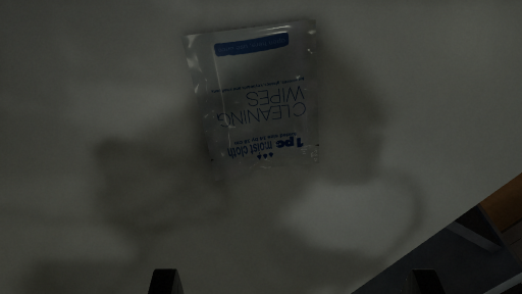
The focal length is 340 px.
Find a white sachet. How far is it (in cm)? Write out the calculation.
Location: (264, 81)
Endpoints: (198, 108), (317, 92)
Size in pixels = sqrt((317 - 198)^2 + (108 - 92)^2) = 120 px
True size ≈ 5.8 cm
Distance = focal length * true size / size in pixels = 340 * 5.8 / 120 = 16.4 cm
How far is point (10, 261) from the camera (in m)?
0.24
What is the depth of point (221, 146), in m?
0.18
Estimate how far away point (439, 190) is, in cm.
20.8
